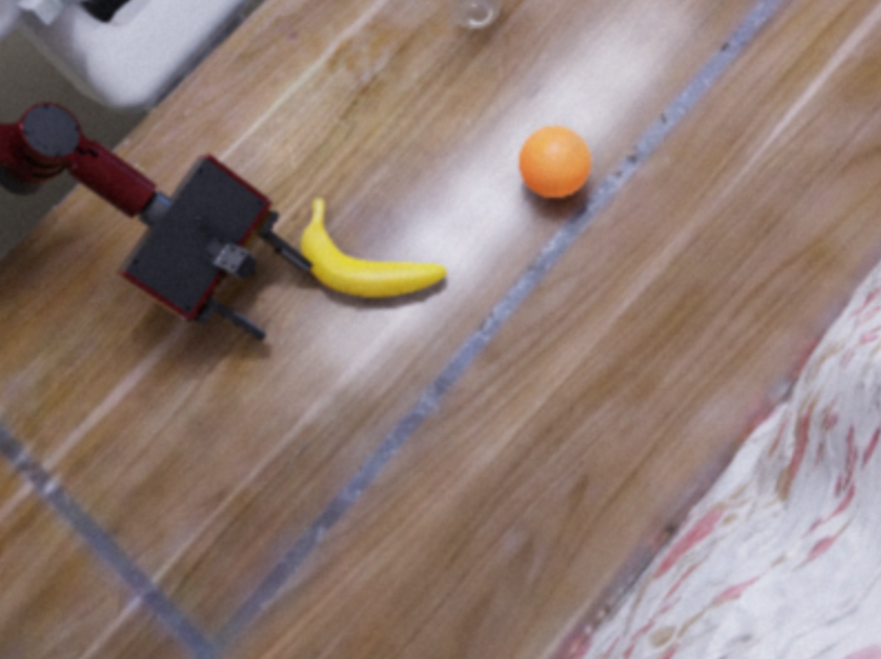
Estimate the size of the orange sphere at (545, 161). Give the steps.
True size ≈ 7.2 cm
Edges: (519, 161), (590, 161)
Size in pixels = 590 - 519 = 71 px
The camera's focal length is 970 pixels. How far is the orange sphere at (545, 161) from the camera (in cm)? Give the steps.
Depth = focal length × true size / size in pixels = 970 × 7.2 / 71 = 98.4 cm
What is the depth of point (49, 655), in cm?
96.8
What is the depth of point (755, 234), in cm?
101.8
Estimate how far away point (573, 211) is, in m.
1.05
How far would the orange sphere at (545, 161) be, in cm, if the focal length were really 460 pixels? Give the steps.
Depth = focal length × true size / size in pixels = 460 × 7.2 / 71 = 46.6 cm
